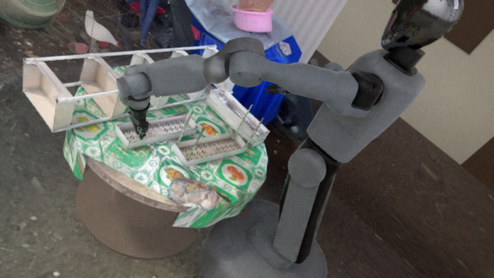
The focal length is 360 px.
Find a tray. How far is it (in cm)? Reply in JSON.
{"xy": [223, 107], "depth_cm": 172.0}
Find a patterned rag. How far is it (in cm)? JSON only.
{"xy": [210, 198], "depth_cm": 132.5}
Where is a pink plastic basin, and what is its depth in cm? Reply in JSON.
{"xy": [265, 20], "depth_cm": 227.8}
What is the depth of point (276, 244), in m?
1.536
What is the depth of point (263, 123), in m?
2.720
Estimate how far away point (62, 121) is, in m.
1.236
